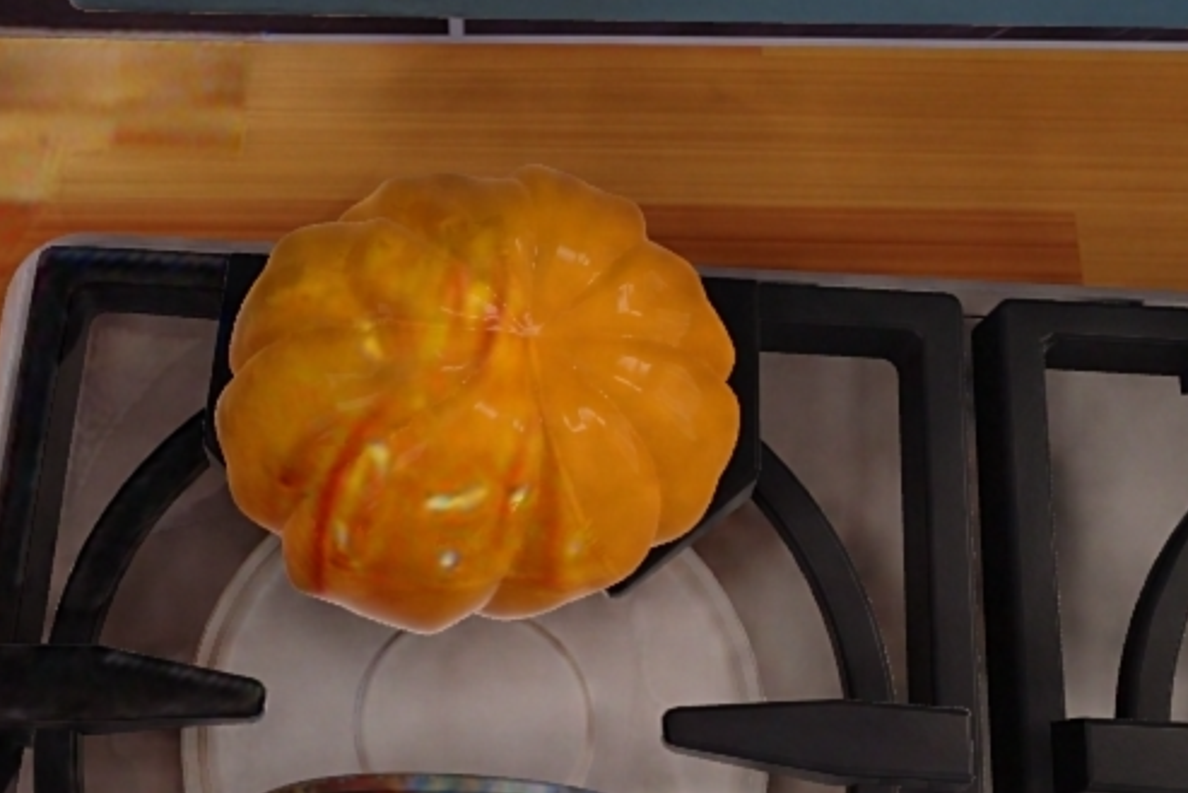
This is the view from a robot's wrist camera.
Estimate the orange toy pumpkin's real width, not how big it looks in the image.
60 mm

